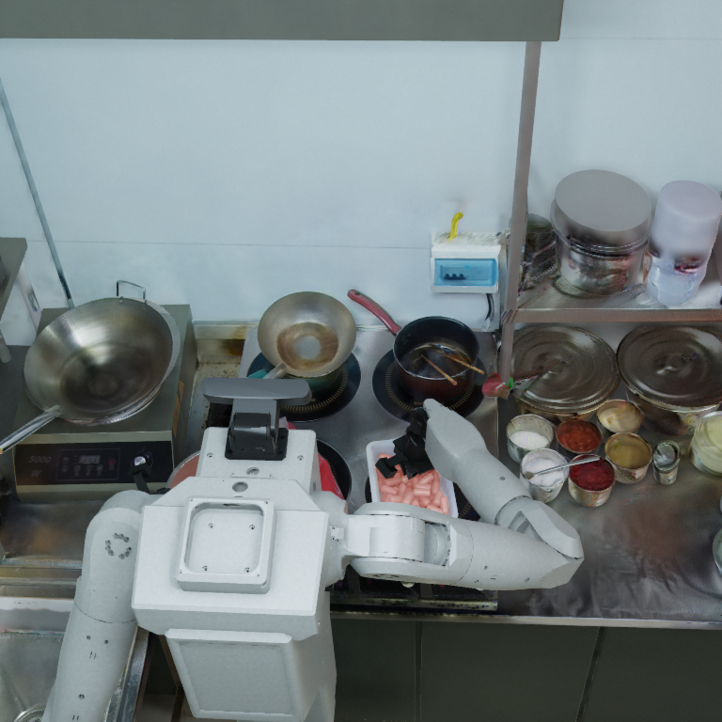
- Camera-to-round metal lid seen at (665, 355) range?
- The range from the camera to the round metal lid seen at (665, 355) is 2.88 m.
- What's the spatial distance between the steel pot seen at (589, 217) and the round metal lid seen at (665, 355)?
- The estimated distance from the round metal lid seen at (665, 355) to the steel pot seen at (589, 217) is 0.60 m.
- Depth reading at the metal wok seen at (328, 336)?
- The metal wok seen at (328, 336) sits 2.85 m from the camera.
